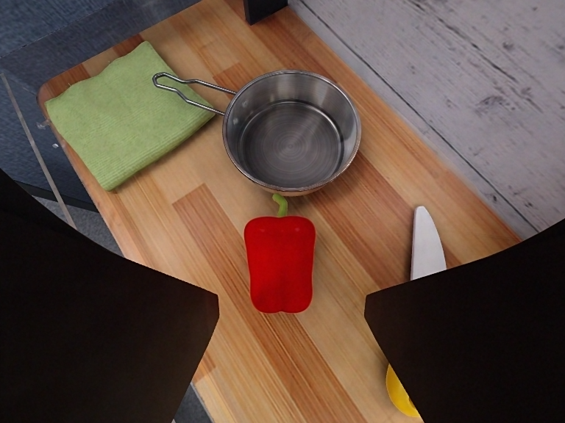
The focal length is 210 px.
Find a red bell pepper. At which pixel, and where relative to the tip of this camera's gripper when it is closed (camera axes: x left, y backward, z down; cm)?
[292,289], offset (-0.1, -1.7, 0.0)

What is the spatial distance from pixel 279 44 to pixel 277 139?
10.3cm

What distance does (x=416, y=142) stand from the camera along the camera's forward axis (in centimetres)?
17.8

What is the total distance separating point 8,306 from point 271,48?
0.246 meters

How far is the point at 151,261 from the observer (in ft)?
0.513

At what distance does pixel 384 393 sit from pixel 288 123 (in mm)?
208

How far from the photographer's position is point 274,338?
0.472ft

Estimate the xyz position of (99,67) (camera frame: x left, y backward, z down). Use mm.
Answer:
(172, -198, -135)

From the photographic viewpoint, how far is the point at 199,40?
8.09 inches

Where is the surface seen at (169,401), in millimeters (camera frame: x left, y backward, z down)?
(31, -57, 52)

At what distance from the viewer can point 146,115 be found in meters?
0.173

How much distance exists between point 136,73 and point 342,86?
181mm

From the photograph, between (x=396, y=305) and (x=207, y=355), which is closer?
(x=396, y=305)

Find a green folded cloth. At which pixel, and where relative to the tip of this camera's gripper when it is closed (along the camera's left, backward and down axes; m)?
(133, 133), offset (0.123, -0.073, -0.105)

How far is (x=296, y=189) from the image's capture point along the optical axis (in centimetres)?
13.9

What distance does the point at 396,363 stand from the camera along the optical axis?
2.78 inches

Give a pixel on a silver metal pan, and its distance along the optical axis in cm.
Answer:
[304, 121], 18.2 cm

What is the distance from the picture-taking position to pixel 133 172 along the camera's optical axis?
16.6 centimetres

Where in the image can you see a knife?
[426, 258]

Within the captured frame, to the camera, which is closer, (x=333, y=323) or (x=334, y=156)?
(x=333, y=323)

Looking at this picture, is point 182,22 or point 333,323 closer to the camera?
point 333,323
